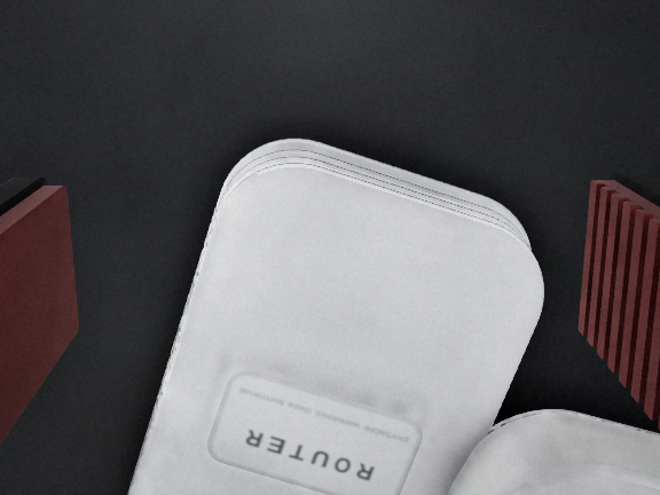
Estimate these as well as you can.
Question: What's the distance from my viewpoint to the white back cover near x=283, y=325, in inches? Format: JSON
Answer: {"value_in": 6.3}

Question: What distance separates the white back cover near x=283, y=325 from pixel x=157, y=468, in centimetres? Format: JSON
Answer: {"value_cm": 4.0}

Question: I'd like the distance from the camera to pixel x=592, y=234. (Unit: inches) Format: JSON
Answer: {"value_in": 4.6}

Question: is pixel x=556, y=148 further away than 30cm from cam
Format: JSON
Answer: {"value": false}

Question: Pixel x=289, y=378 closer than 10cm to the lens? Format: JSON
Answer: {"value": false}

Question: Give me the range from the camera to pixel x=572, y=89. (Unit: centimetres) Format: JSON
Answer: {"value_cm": 16.7}

